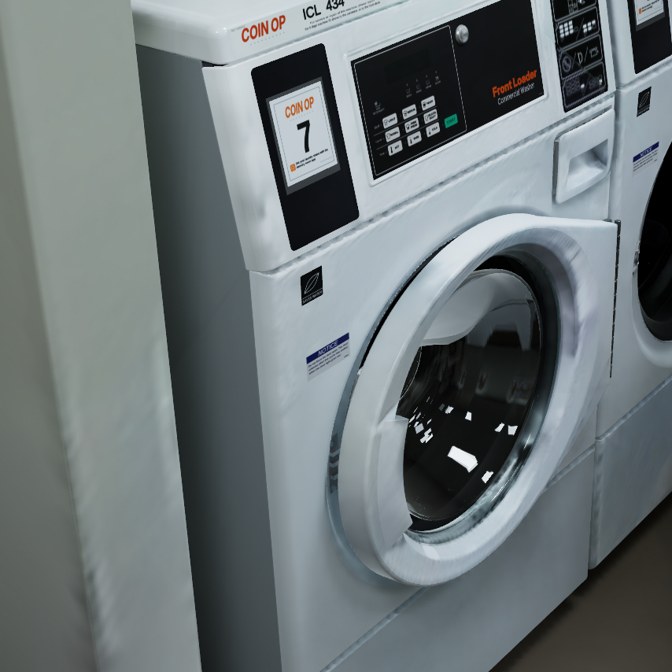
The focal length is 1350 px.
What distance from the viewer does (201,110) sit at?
133.6 cm

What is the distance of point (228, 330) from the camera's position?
145.0 cm

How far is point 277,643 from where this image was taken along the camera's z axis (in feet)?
5.360

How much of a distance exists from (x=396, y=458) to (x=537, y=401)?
392mm

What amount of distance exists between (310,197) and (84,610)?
480mm

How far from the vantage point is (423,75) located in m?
1.501

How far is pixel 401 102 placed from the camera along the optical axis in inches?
58.25

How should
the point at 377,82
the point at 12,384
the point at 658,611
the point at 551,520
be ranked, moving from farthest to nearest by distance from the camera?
the point at 658,611 → the point at 551,520 → the point at 377,82 → the point at 12,384

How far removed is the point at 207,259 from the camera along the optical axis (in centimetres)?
142.6

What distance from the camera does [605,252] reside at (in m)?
1.847

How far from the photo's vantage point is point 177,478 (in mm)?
1421

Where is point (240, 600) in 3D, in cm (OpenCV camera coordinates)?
(-11.6, 32.3, 165.2)

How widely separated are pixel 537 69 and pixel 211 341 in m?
0.539

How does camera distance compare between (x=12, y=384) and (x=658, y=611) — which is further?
(x=658, y=611)

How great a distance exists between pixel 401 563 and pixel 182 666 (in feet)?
0.967

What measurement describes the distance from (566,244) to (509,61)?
0.266 metres

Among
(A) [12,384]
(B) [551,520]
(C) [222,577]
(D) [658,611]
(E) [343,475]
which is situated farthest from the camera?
(D) [658,611]

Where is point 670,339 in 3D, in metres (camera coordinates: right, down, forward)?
(0.562, 0.006, 2.254)

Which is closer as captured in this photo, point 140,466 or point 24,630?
point 140,466

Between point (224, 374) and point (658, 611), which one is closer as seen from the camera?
point (224, 374)

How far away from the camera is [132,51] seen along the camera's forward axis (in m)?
1.198

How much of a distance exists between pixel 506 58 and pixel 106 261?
1.997 ft

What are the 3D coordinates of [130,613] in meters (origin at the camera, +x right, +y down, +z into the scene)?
(-0.216, 0.291, 1.427)
